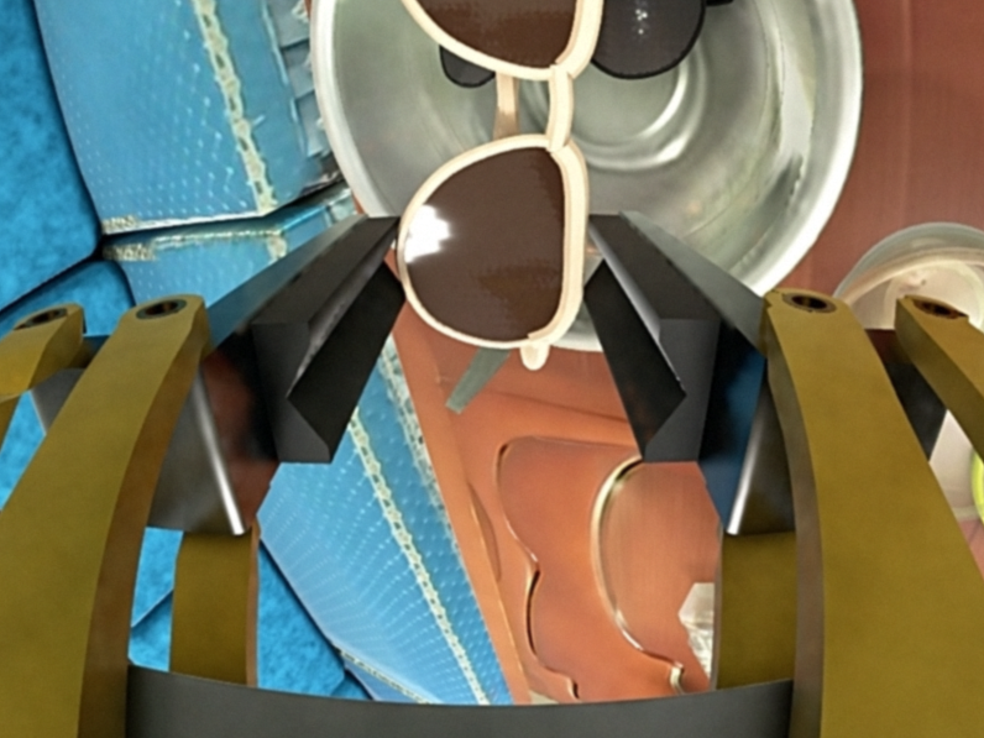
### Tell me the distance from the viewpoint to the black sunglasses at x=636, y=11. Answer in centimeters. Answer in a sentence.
The camera is 18.5 centimeters from the black sunglasses at x=636, y=11.

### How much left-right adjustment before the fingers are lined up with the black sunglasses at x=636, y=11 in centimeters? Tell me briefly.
5.1 centimeters to the right, roughly.

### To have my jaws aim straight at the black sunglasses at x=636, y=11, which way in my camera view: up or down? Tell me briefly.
Up.

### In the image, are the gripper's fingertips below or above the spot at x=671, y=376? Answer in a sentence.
In the image, the gripper's fingertips are above the spot at x=671, y=376.

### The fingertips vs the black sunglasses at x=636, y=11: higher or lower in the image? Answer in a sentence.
In the image, the fingertips appear lower than the black sunglasses at x=636, y=11.

